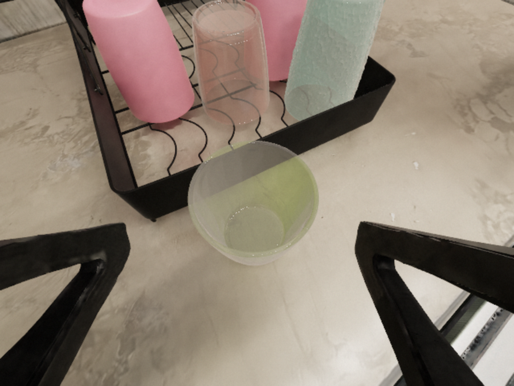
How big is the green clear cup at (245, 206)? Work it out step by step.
Real size ≈ 8.3 cm
Edges: (209, 243), (297, 155)
Apparent size = √((297 − 209)² + (243 − 155)²) = 124 px
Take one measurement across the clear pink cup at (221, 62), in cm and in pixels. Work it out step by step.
Real size ≈ 7.0 cm
Edges: (196, 65), (266, 58)
Apparent size = √((266 − 196)² + (65 − 58)²) = 70 px
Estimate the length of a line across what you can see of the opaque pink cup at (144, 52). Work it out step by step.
Real size ≈ 7.0 cm
Edges: (107, 69), (175, 40)
Apparent size = √((175 − 107)² + (69 − 40)²) = 74 px
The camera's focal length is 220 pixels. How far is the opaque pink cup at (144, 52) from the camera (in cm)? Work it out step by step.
Depth = focal length × real size ÷ apparent size = 220 × 7.0 ÷ 74 = 20.8 cm
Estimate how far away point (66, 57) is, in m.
0.36
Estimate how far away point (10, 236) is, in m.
0.22
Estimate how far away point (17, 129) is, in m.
0.29
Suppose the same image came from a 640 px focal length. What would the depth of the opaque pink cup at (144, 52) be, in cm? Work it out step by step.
Depth = focal length × real size ÷ apparent size = 640 × 7.0 ÷ 74 = 60.5 cm
